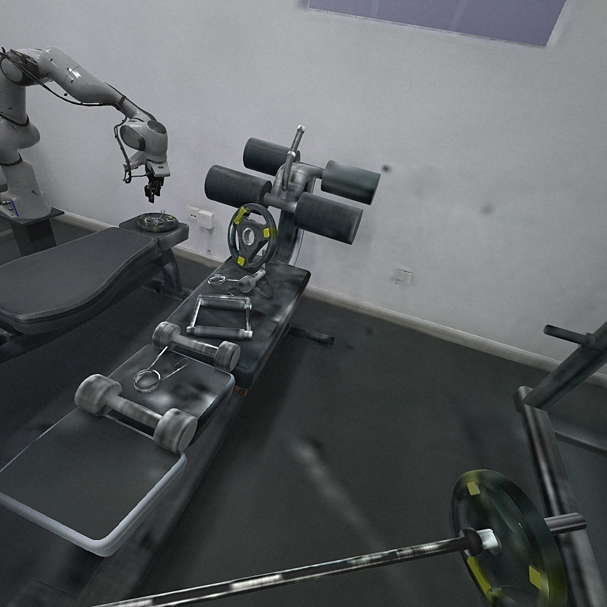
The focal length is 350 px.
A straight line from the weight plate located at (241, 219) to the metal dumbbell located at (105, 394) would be 85.5 centimeters long.
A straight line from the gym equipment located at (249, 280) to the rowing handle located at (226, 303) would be 13.0 centimeters long.
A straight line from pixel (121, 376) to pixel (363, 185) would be 122.4 centimeters long.
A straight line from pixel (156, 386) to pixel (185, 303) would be 36.8 centimeters long.
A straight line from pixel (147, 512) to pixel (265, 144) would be 151.0 centimeters long.
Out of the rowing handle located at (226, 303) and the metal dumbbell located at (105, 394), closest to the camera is the metal dumbbell.
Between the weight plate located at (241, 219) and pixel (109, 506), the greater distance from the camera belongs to the weight plate located at (241, 219).
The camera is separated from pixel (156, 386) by 87.7 centimeters.
